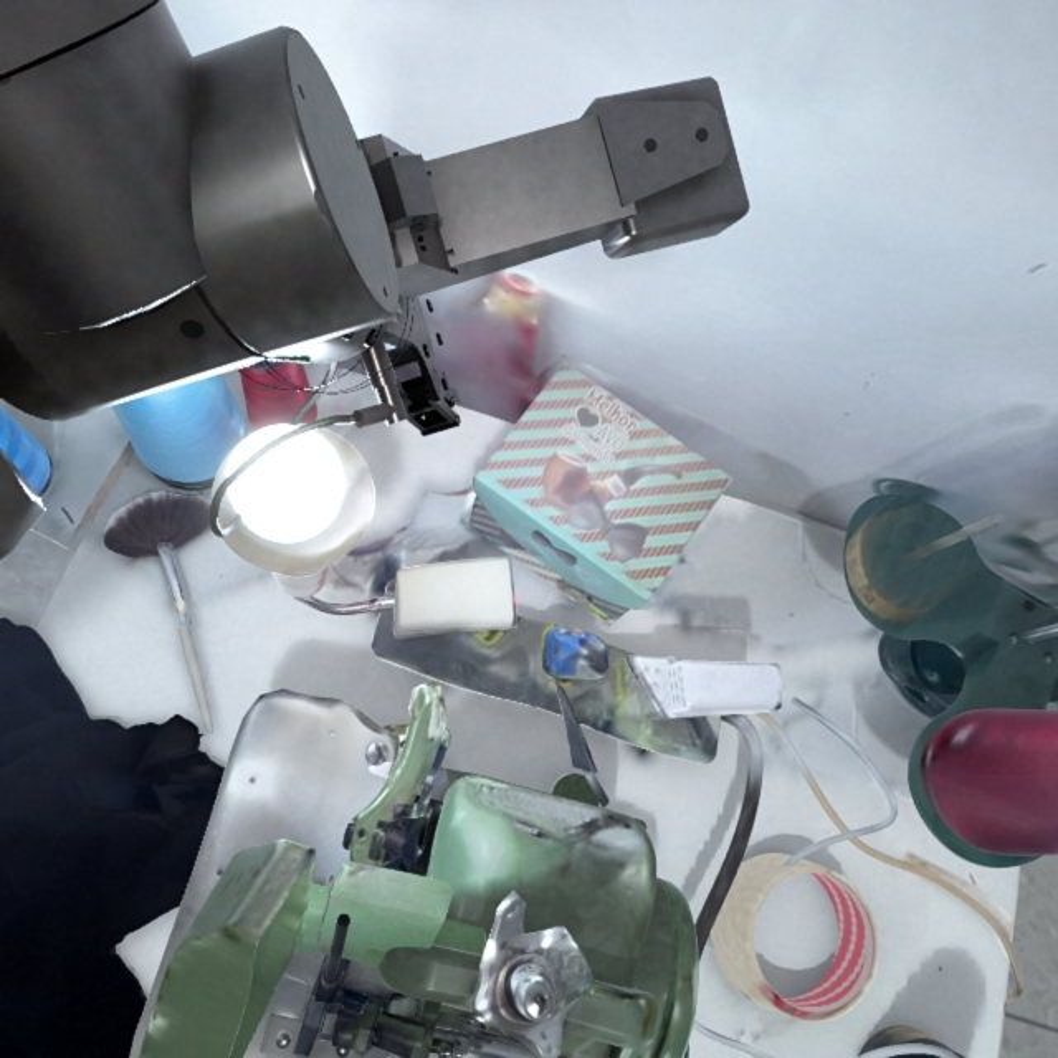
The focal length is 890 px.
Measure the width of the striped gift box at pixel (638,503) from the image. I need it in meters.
0.13 metres
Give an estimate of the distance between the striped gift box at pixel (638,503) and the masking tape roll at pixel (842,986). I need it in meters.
0.33 metres
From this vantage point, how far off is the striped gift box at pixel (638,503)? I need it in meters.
0.55 metres
